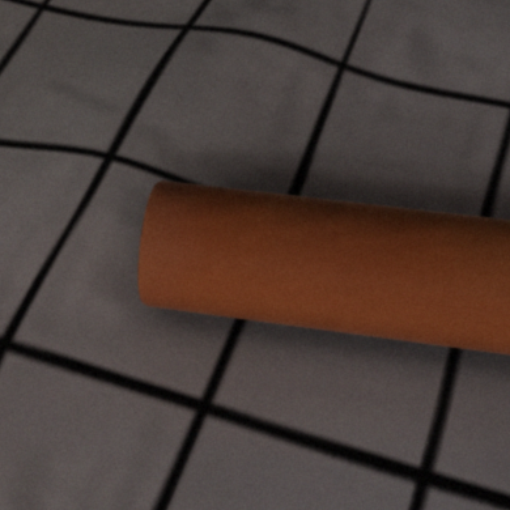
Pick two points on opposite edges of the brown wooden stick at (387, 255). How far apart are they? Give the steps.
True size ≈ 2.3 cm
Endpoints: (378, 337), (393, 206)
Size in the image = sqrt((393 - 378)^2 + (337 - 206)^2) = 132 px
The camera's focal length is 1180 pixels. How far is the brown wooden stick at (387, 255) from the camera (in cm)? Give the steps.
Distance from the camera = focal length * true size / size in the image = 1180 * 2.3 / 132 = 20.6 cm
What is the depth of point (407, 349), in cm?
21.4
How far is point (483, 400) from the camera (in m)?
0.21
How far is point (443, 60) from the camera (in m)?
0.27
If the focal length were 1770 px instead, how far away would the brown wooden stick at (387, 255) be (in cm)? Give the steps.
Distance from the camera = focal length * true size / size in the image = 1770 * 2.3 / 132 = 30.8 cm
